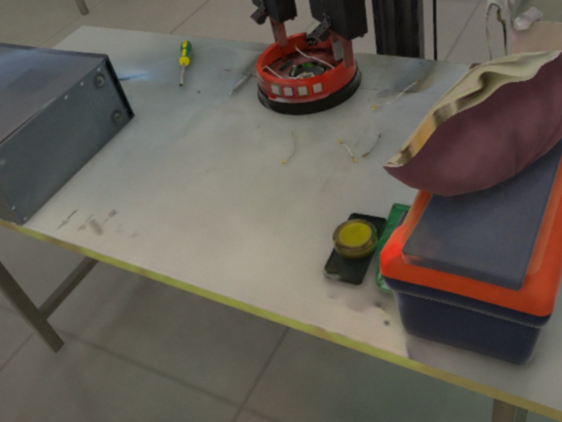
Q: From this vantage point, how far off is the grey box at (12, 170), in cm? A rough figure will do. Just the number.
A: 114
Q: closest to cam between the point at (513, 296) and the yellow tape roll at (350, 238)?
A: point at (513, 296)
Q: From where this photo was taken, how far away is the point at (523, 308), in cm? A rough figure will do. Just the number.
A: 66
